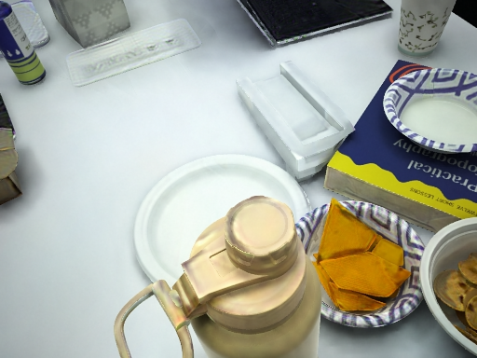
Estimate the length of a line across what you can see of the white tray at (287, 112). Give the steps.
True size ≈ 10.3 cm
Opposite edges: (265, 134), (325, 95)
Size in pixels = sqrt((325 - 265)^2 + (134 - 95)^2) = 72 px
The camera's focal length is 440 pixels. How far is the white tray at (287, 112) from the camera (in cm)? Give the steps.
Distance = focal length * true size / size in pixels = 440 * 10.3 / 72 = 62.9 cm
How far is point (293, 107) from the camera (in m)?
0.65
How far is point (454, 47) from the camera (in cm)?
73.9
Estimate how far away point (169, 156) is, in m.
0.65
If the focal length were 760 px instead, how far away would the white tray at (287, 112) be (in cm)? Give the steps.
Distance = focal length * true size / size in pixels = 760 * 10.3 / 72 = 108.7 cm
